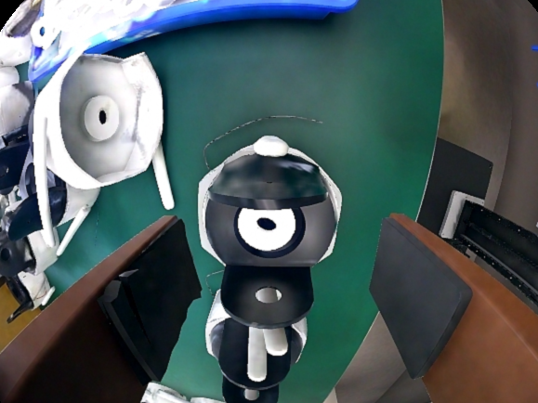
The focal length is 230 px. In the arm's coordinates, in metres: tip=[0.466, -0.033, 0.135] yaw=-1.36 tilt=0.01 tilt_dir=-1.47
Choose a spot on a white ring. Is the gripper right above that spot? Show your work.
White ring: pixel (255, 234)
Spot straight below the gripper: (280, 195)
Error right in the picture ≈ -0.019 m
Error up in the picture ≈ -0.038 m
Picture right, in the arm's axes = (cos(yaw), sin(yaw)) = (cos(-1.36), sin(-1.36)) = (0.209, -0.978)
Picture up, in the arm's axes = (-sin(yaw), cos(yaw)) = (0.978, 0.209)
Move = error right · picture right + error up · picture up = -0.019 · (0.209, -0.978) + (-0.038) · (0.978, 0.209) = (-0.041, 0.011) m
New position = tip + move = (0.466, -0.033) + (-0.041, 0.011) = (0.425, -0.022) m
Distance to move = √((-0.041)² + 0.011²) = 0.042 m
Lined up (within 0.02 m)? 0.042 ≥ 0.02, so no
